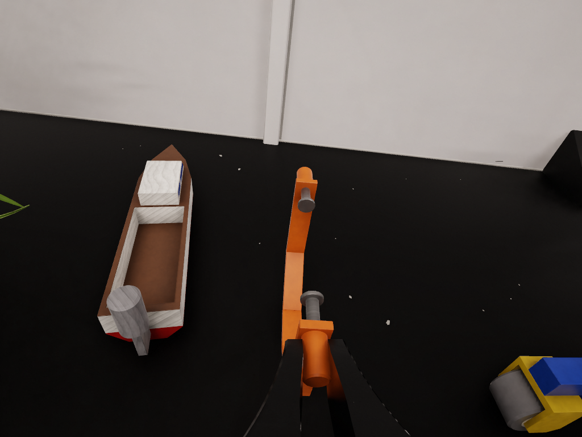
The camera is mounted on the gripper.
- how far away is the spot at pixel 528,219 from the camera in this shot
(Unit: cm)
- About 41.7cm.
- How far away from the viewer does the boat seen at 132,295 sit in cm?
- About 18.7cm.
- Find the distance between the orange angular bar seen at 312,343 and the camera. (Unit: cm)
- About 12.8cm.
- Estimate the real-world distance between the boat seen at 132,295 and the orange angular bar seen at 312,343. (Unit: cm)
- About 11.6cm.
- Which object, the spot at pixel 500,283 or the spot at pixel 361,142, has more distance to the camera?
- The spot at pixel 361,142.
